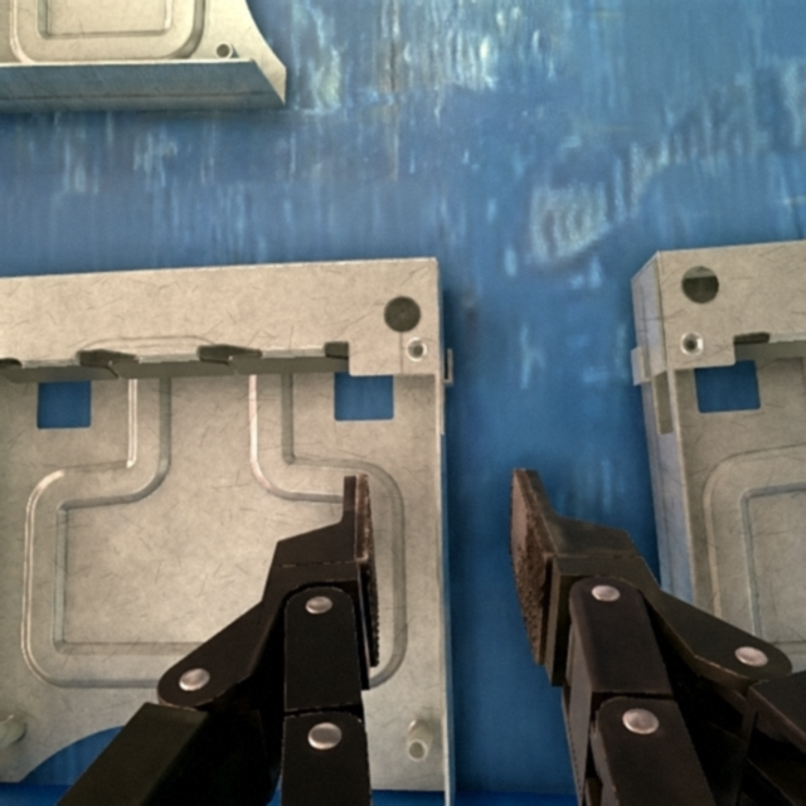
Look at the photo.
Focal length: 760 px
The distance from the fingertips to the spot at 323,385 is 1.6 inches.
For the fingers to line up with the spot at 45,456, the hand should shift 3.7 inches left.
The spot at 479,38 is located 4.6 inches from the end effector's fingertips.
To line the gripper up with the spot at 45,456 in its own frame, it must move 0.1 inches up.
